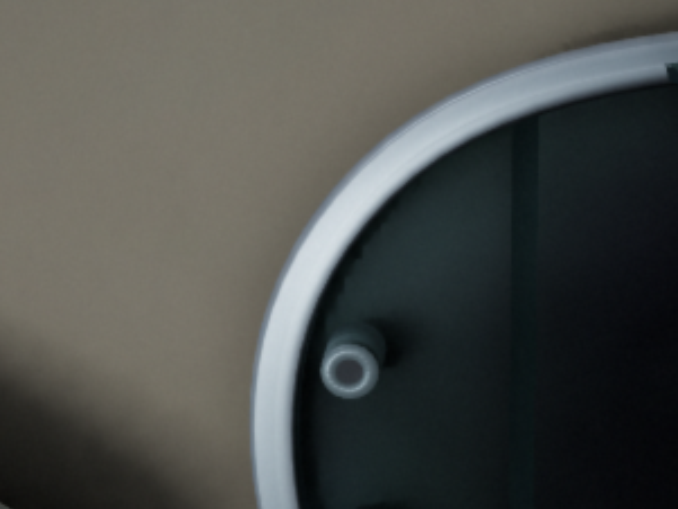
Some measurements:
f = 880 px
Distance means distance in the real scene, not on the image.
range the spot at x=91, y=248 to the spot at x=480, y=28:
8.7 cm.
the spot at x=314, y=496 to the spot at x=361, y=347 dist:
3.6 cm.
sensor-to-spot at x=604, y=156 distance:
13.6 cm.
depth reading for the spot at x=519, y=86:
13.5 cm.
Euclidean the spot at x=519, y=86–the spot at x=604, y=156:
1.8 cm.
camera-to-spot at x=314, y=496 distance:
16.1 cm.
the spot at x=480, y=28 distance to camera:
16.5 cm.
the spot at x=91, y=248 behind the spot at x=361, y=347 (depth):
4.3 cm.
